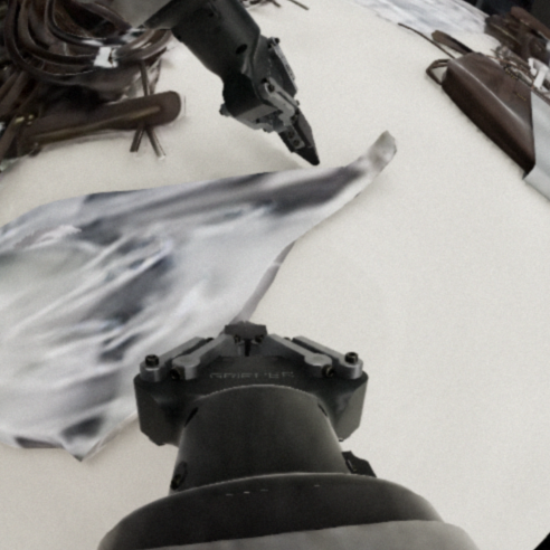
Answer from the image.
Q: Calculate the distance from point (8,261) to the dark brown handbags located at (24,35).
A: Around 27.4 cm.
Q: Calculate the distance from point (170,313) to point (313,398).
A: Around 14.8 cm.
Q: Calculate the distance from point (167,98) to point (321,185).
A: Around 19.7 cm.
